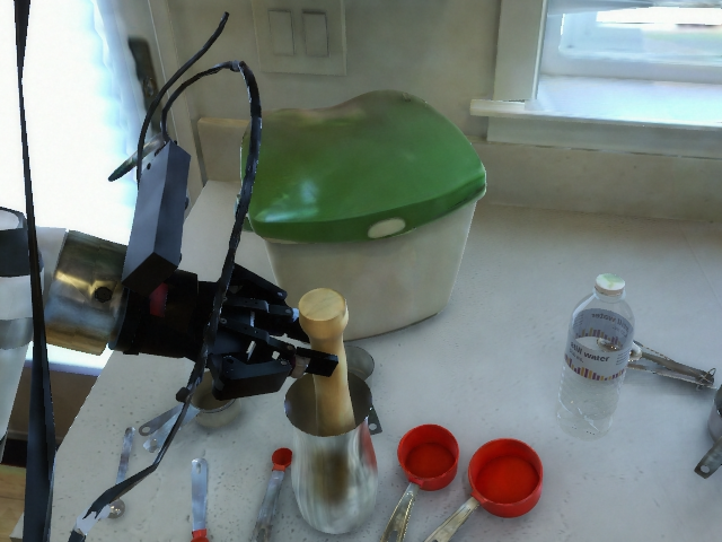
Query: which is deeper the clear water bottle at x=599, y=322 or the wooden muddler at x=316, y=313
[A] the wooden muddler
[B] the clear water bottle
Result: [B] the clear water bottle
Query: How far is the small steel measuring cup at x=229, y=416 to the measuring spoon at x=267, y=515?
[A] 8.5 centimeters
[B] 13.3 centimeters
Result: [B] 13.3 centimeters
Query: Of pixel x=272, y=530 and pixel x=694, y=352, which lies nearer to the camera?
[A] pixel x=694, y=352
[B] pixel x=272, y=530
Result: [B] pixel x=272, y=530
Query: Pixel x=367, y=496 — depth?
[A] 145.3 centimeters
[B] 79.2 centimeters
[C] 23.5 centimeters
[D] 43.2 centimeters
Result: [B] 79.2 centimeters
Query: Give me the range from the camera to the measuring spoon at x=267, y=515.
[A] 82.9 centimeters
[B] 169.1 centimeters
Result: [A] 82.9 centimeters
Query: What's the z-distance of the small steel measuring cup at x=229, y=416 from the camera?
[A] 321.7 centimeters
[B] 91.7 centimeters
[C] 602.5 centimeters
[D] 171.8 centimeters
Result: [B] 91.7 centimeters
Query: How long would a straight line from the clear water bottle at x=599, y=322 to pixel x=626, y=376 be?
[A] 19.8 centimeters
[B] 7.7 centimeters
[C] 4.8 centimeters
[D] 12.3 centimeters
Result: [A] 19.8 centimeters
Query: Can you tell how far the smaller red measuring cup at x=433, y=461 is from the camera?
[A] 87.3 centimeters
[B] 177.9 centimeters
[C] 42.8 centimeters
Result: [A] 87.3 centimeters
